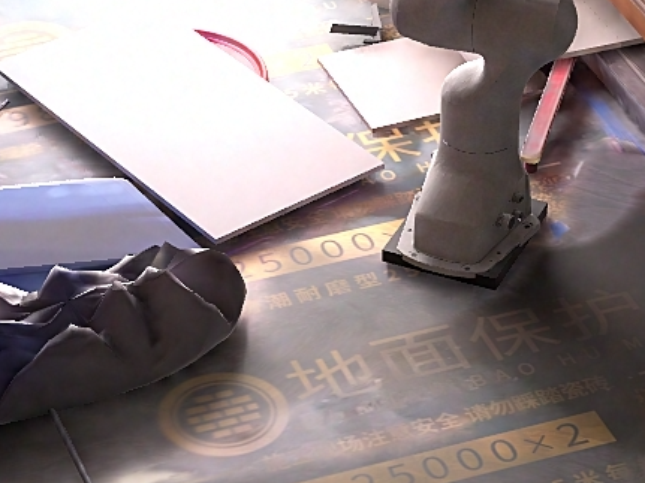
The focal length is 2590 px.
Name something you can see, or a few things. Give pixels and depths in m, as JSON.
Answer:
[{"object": "large pale panel", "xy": [226, 133], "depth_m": 3.888}]

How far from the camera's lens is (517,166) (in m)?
3.653

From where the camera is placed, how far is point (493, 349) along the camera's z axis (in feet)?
11.492

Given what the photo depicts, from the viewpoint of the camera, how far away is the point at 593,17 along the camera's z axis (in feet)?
13.464

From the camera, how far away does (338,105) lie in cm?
399.8

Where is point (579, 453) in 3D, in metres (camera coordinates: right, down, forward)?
(0.326, 0.270, 3.326)

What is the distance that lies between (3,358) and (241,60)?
3.016 feet

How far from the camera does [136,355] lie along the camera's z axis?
3411 millimetres

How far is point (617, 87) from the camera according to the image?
3.992 metres

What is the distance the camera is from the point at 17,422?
11.097ft

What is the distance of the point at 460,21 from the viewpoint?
3.489 metres

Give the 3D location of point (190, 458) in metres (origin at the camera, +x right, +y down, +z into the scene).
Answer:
(-0.169, 0.278, 3.322)
